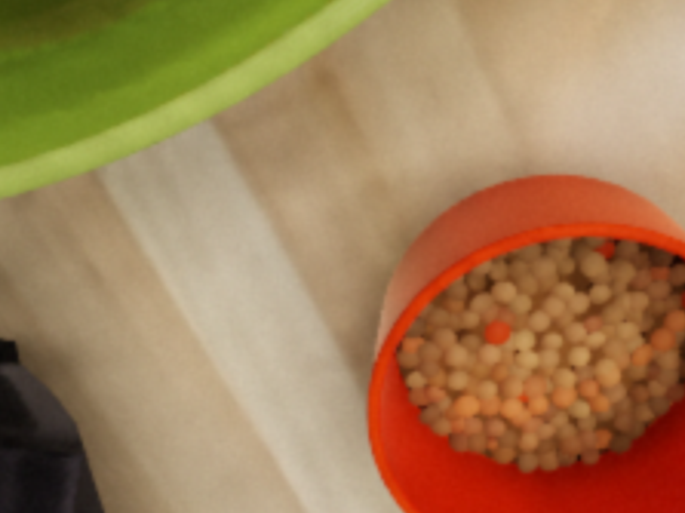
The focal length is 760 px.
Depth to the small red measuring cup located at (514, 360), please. It's roughly 15.9 cm from the lens.
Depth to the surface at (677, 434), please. It's roughly 15.7 cm from the lens.
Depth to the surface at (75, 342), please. It's roughly 17.5 cm from the lens.
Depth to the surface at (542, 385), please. It's roughly 16.0 cm from the lens.
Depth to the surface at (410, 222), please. It's roughly 15.7 cm from the lens.
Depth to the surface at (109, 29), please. It's roughly 10.3 cm from the lens.
